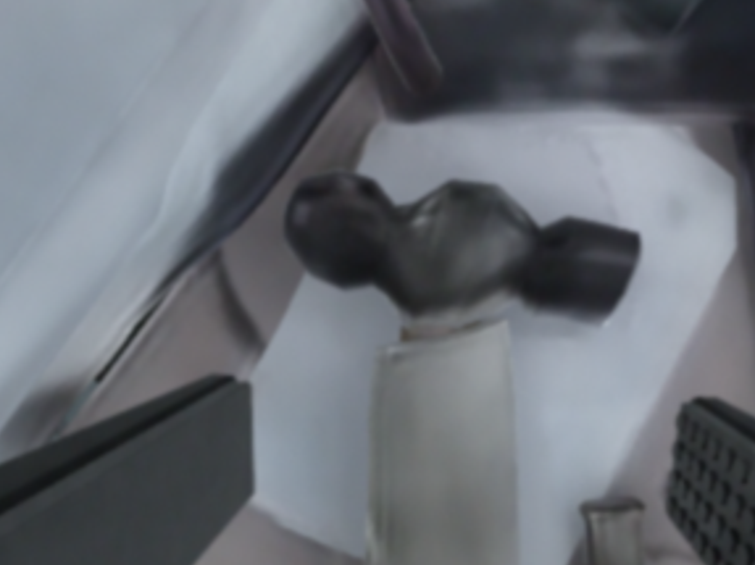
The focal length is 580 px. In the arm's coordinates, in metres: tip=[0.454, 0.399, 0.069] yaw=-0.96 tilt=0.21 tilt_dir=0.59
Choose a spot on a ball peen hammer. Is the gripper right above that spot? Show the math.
Ball peen hammer: at (461, 264)
Spot straight below the gripper: (458, 418)
Offset right in the image: about -0.001 m
Offset up in the image: about 0.036 m
Image right, in the arm's axes = (cos(yaw), sin(yaw)) = (cos(-0.96), sin(-0.96)) = (0.574, -0.819)
Image up, in the arm's axes = (-sin(yaw), cos(yaw)) = (0.819, 0.574)
Move = offset right * image right + offset up * image up = -0.001 * (0.574, -0.819) + 0.036 * (0.819, 0.574) = (0.029, 0.021) m
New position = tip + move = (0.454, 0.399) + (0.029, 0.021) = (0.483, 0.420) m
Distance to move = sqrt(0.029^2 + 0.021^2) = 0.036 m
Lined up (within 0.02 m)? 0.036 >= 0.02, so no
